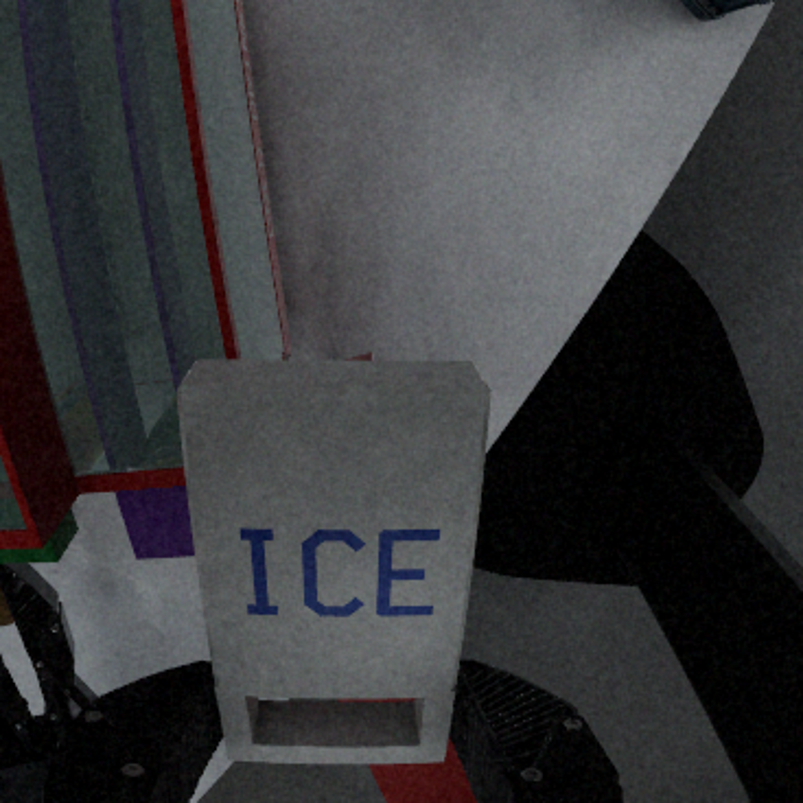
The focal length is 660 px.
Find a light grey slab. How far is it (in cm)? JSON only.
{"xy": [364, 456], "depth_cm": 14.7}
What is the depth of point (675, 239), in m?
1.11
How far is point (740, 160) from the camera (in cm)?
105.8
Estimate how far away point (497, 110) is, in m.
0.35
